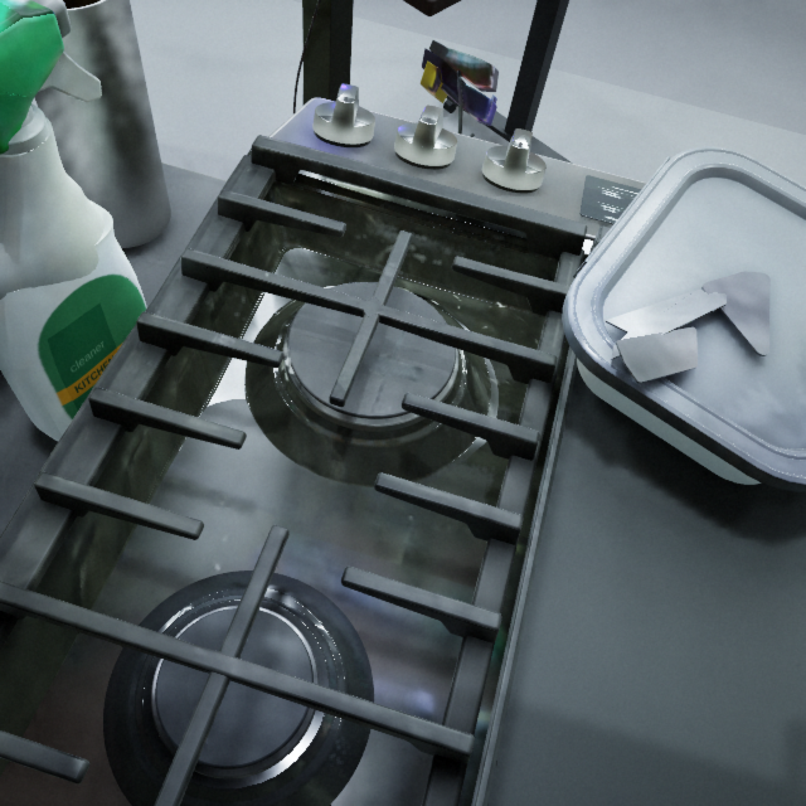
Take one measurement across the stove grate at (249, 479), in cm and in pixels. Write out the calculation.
Actual span ≈ 26.0 cm
Endpoints: (60, 437), (517, 540)
Span in the image = √((517 - 60)² + (540 - 437)²) = 468 px
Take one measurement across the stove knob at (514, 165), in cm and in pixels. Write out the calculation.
Actual span ≈ 5.0 cm
Endpoints: (508, 191), (523, 129)
Span in the image = √((523 - 508)² + (191 - 129)²) = 64 px
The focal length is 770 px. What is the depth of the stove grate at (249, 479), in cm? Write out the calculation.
Distance = focal length · actual span / span in the image = 770 · 26.0 / 468 = 42.8 cm
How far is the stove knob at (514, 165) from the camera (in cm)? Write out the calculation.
Distance = focal length · actual span / span in the image = 770 · 5.0 / 64 = 60.2 cm
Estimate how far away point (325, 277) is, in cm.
58.5
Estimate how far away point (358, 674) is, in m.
0.420
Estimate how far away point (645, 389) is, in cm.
40.1
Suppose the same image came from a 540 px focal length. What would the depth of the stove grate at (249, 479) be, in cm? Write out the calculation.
Distance = focal length · actual span / span in the image = 540 · 26.0 / 468 = 30.0 cm
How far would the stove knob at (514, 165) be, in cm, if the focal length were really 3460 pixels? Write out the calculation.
Distance = focal length · actual span / span in the image = 3460 · 5.0 / 64 = 270.3 cm
